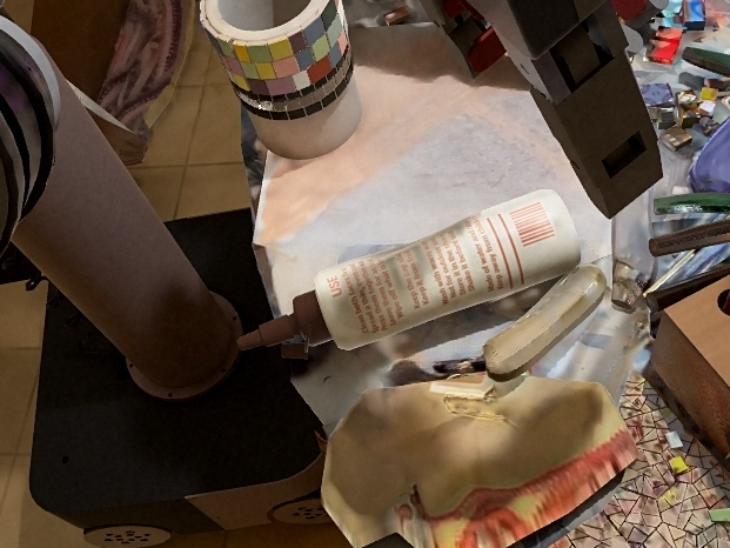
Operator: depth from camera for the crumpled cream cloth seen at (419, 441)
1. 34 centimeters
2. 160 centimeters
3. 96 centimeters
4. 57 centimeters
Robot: 4
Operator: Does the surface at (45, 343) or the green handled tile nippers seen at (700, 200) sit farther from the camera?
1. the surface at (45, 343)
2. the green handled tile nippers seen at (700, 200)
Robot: 1
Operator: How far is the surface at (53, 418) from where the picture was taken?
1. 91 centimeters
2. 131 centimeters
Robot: 2
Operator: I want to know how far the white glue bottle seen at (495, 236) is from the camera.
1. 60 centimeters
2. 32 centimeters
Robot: 1
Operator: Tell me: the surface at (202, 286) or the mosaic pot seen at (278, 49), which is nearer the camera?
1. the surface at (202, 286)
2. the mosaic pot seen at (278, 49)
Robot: 2
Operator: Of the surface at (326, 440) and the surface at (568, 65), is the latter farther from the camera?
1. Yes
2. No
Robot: 2
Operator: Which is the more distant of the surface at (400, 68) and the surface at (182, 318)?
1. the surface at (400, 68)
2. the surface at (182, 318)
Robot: 2
